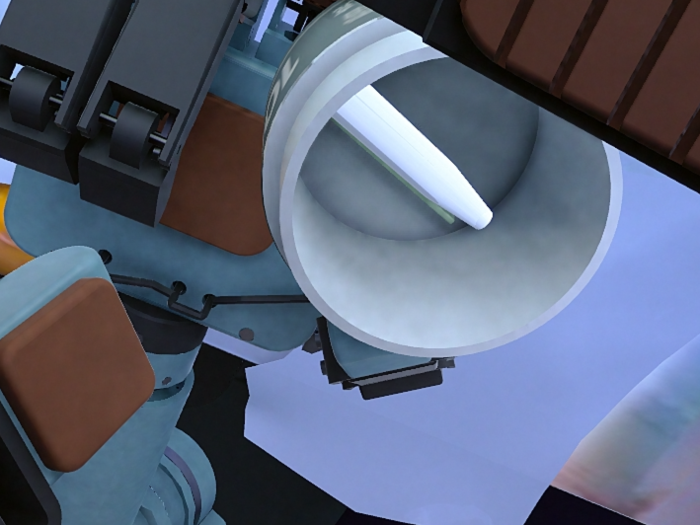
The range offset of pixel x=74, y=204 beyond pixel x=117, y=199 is 2.4 inches.
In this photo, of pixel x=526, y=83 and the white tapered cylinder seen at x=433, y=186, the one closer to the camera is pixel x=526, y=83.
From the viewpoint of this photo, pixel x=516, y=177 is 7.0 inches away.
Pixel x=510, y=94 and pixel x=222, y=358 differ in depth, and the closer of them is pixel x=510, y=94.
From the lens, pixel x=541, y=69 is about 1.8 inches away.
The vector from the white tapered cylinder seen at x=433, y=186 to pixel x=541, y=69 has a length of 4.8 inches.
